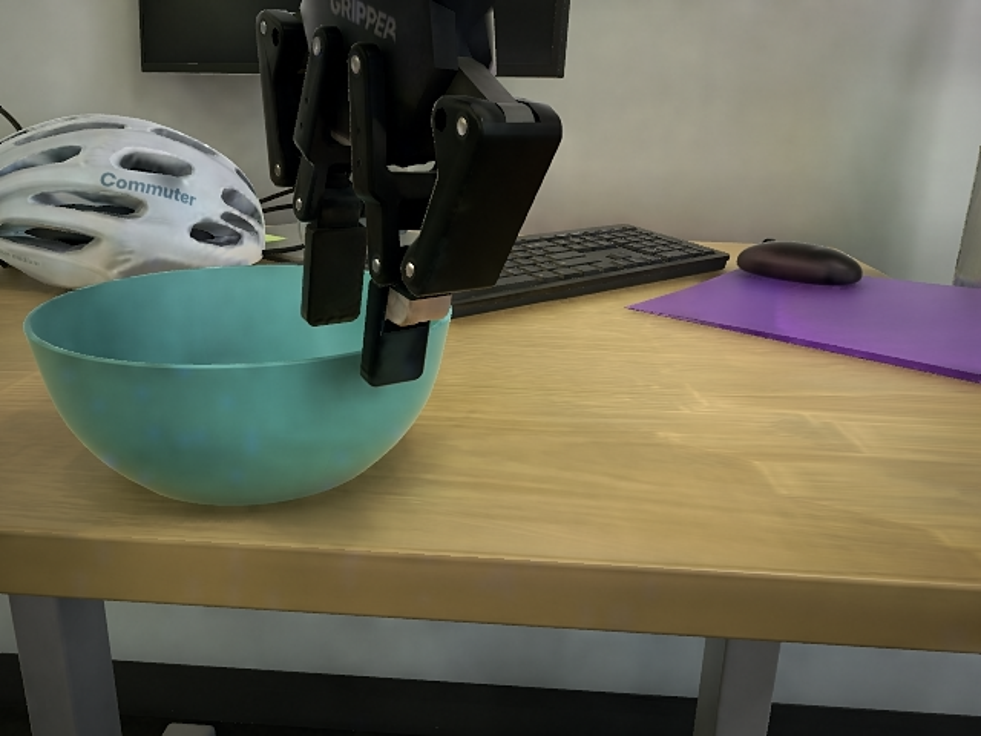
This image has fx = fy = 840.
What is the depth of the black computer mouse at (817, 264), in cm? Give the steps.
Real size: about 10.7 cm
Edge pixels: (739, 253), (862, 271)
Size in the image = sqrt((862 - 739)^2 + (271 - 253)^2) = 124 px
Depth = focal length * real size / size in the image = 840 * 10.7 / 124 = 72.5 cm
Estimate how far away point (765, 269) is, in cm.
74.4
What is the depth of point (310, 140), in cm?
26.5
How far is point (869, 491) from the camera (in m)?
0.358
